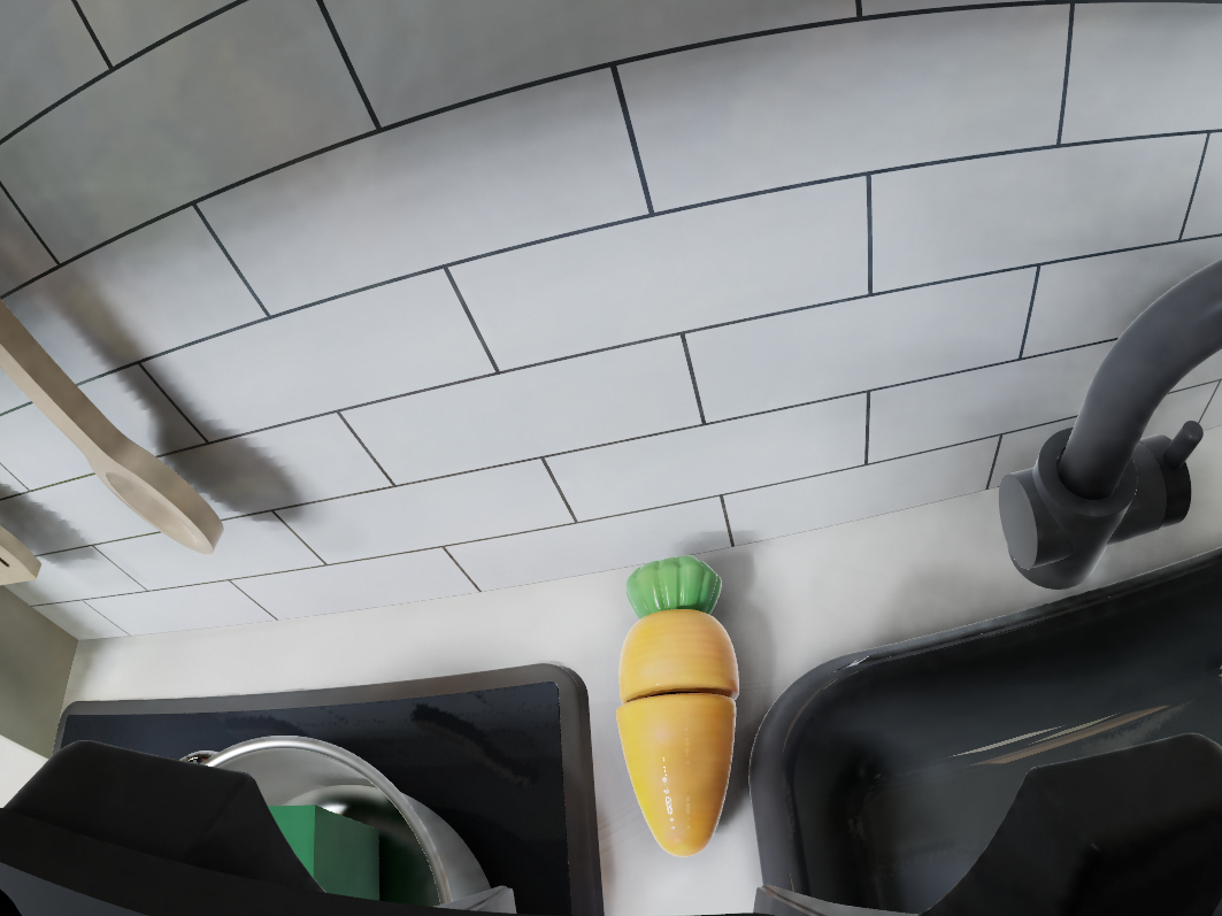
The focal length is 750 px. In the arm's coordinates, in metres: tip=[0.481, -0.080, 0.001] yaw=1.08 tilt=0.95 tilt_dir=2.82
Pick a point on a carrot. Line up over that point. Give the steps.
Carrot: at (697, 752)
Where the gripper would land: (690, 915)
Gap right in the image ≈ 0.007 m
Gap up in the image ≈ 0.046 m
Image right, in the arm's axes = (cos(yaw), sin(yaw)) = (cos(1.08), sin(1.08)) = (0.471, 0.882)
Image up, in the arm's axes = (-sin(yaw), cos(yaw)) = (-0.882, 0.471)
Move = gap right · image right + gap up · image up = 0.007 · (0.471, 0.882) + 0.046 · (-0.882, 0.471) = (-0.037, 0.028) m
New position = tip + move = (0.481, -0.080) + (-0.037, 0.028) = (0.444, -0.052) m
Distance to move = √((-0.037)² + 0.028²) = 0.046 m
Lined up before the move (within 0.02 m)? 0.046 ≥ 0.02, so no
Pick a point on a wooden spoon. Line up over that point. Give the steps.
Wooden spoon: at (152, 484)
Where the gripper would land: (690, 915)
Gap right in the image ≈ -0.124 m
Gap up in the image ≈ 0.091 m
Image right, in the arm's axes = (cos(yaw), sin(yaw)) = (cos(1.08), sin(1.08)) = (0.471, 0.882)
Image up, in the arm's axes = (-sin(yaw), cos(yaw)) = (-0.882, 0.471)
Move = gap right · image right + gap up · image up = -0.124 · (0.471, 0.882) + 0.091 · (-0.882, 0.471) = (-0.139, -0.067) m
New position = tip + move = (0.481, -0.080) + (-0.139, -0.067) = (0.342, -0.147) m
Distance to move = √((-0.139)² + (-0.067)²) = 0.154 m
Lined up before the move (within 0.02 m)? 0.154 ≥ 0.02, so no
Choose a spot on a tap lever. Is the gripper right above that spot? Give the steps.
Tap lever: at (1173, 453)
Where the gripper would land: (690, 915)
Gap right in the image ≈ 0.169 m
Gap up in the image ≈ 0.108 m
Image right, in the arm's axes = (cos(yaw), sin(yaw)) = (cos(1.08), sin(1.08)) = (0.471, 0.882)
Image up, in the arm's axes = (-sin(yaw), cos(yaw)) = (-0.882, 0.471)
Move = gap right · image right + gap up · image up = 0.169 · (0.471, 0.882) + 0.108 · (-0.882, 0.471) = (-0.016, 0.200) m
New position = tip + move = (0.481, -0.080) + (-0.016, 0.200) = (0.465, 0.120) m
Distance to move = √((-0.016)² + 0.200²) = 0.201 m
Lined up (within 0.02 m)? 0.201 ≥ 0.02, so no
